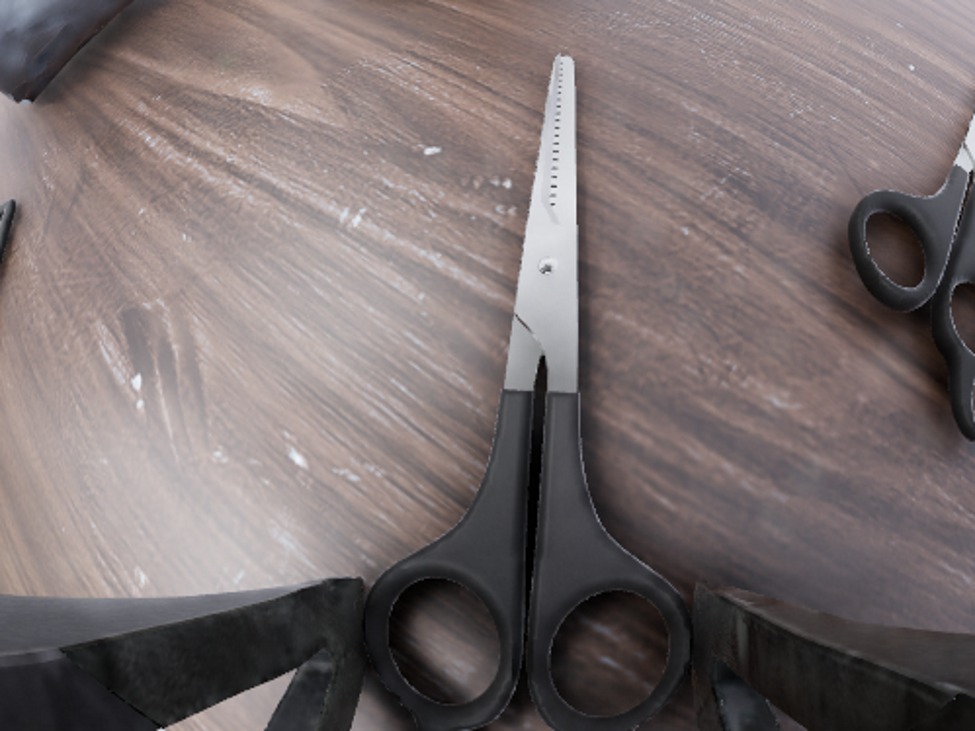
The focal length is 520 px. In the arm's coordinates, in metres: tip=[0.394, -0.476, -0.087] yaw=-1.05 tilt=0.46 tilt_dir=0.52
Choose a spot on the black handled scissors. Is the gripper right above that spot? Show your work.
Black handled scissors: pixel (940, 280)
Going straight down, the gripper lands at: (526, 625)
Offset right in the image ≈ 0.095 m
Offset up in the image ≈ 0.064 m
Image right, in the arm's axes = (cos(yaw), sin(yaw)) = (cos(-1.05), sin(-1.05)) = (0.498, -0.867)
Image up, in the arm's axes = (-sin(yaw), cos(yaw)) = (0.867, 0.498)
Move = offset right × image right + offset up × image up = 0.095 × (0.498, -0.867) + 0.064 × (0.867, 0.498) = (0.103, -0.050) m
New position = tip + move = (0.394, -0.476) + (0.103, -0.050) = (0.497, -0.526) m
Length of the move = √(0.103² + (-0.050)²) = 0.114 m
Lined up (within 0.02 m)? 0.114 ≥ 0.02, so no
